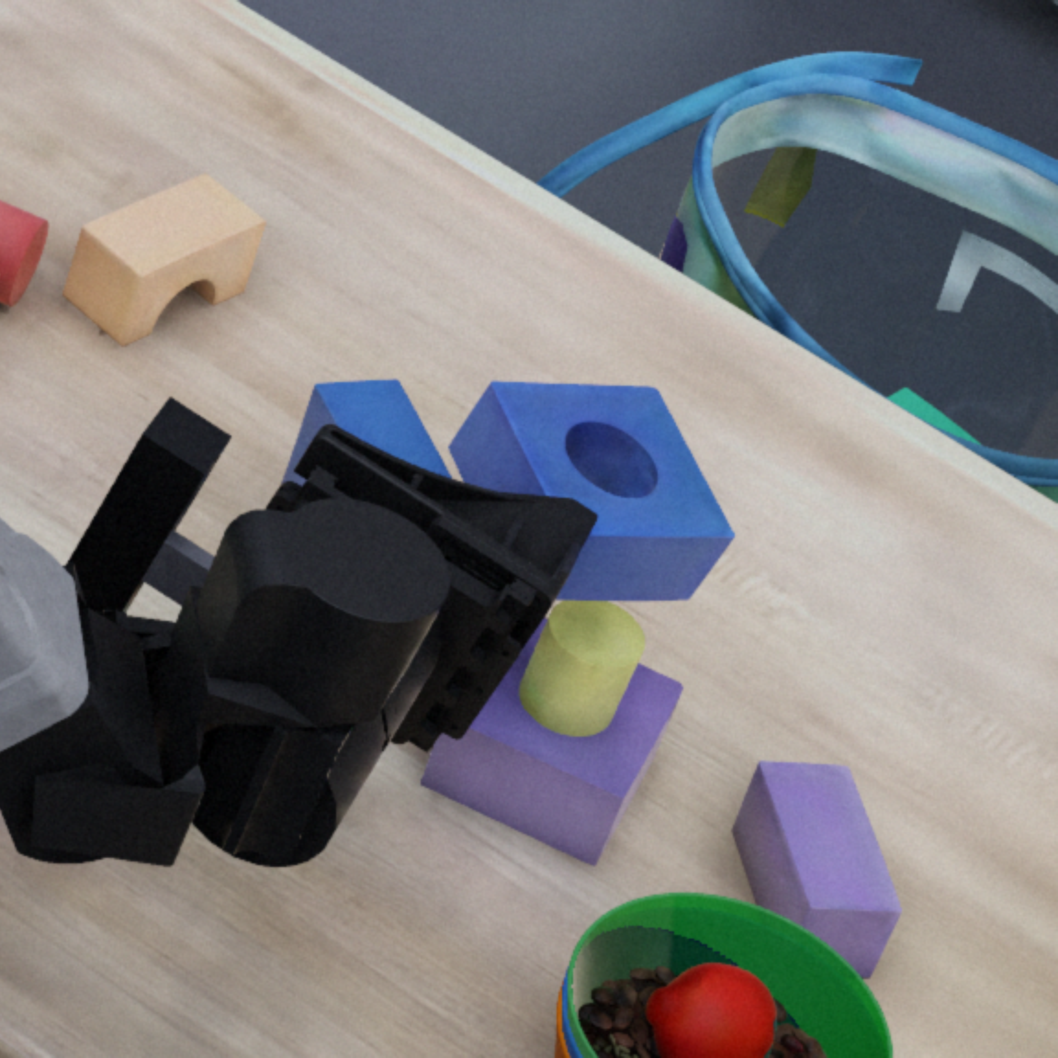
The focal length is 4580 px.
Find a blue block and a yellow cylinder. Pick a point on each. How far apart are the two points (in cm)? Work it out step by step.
Blue block: pixel (682, 520), depth ~ 167.2 cm
Yellow cylinder: pixel (566, 698), depth ~ 173.3 cm
Difference in the image plane ~ 7.8 cm
Depth difference = 173.3 - 167.2 = 6.1 cm
Distance = sqrt(difference in the image plane**2 + depth difference**2) = sqrt(7.8**2 + 6.1**2) = 9.9 cm
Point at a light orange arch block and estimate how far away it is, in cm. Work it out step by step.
Position in the image: (123, 300)
Edge pixels: (69, 301), (258, 215)
Size in pixels = sqrt((258 - 69)**2 + (301 - 215)**2) = 208 px
Real size ~ 8.8 cm
Depth = focal length * real size / size in pixels = 4580 * 8.8 / 208 = 193.8 cm
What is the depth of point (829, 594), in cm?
190.9
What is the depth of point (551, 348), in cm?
198.5
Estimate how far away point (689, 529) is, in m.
1.670
